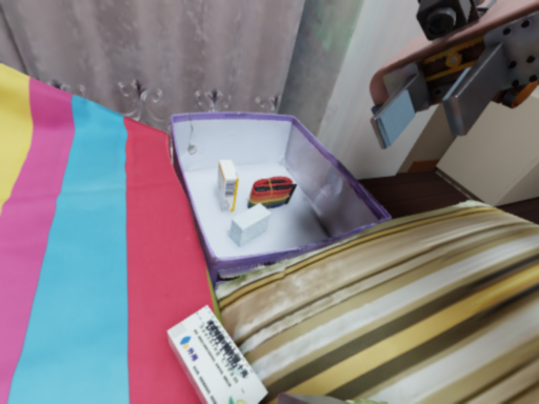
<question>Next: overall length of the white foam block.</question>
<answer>7.4cm</answer>
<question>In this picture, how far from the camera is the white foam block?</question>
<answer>39.1cm</answer>
